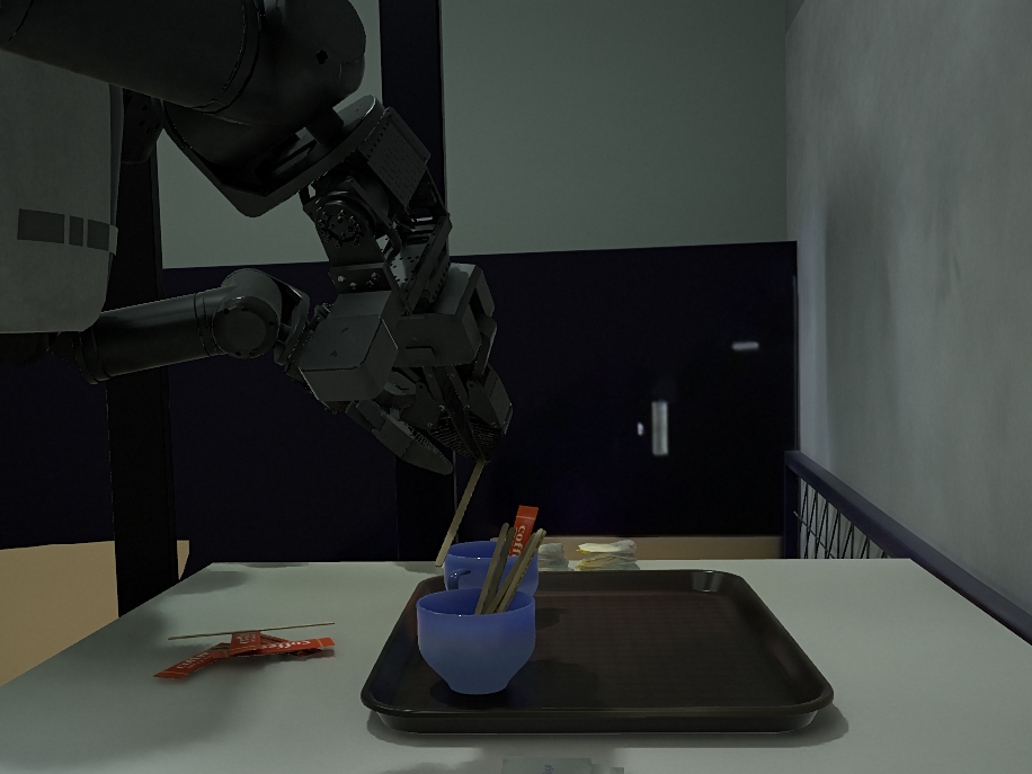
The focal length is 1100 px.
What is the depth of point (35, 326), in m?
0.923
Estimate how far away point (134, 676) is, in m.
0.862
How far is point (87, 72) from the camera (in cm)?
57.0
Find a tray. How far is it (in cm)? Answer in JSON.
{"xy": [611, 631], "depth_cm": 93.8}
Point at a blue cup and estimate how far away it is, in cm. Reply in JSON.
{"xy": [482, 668], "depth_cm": 76.0}
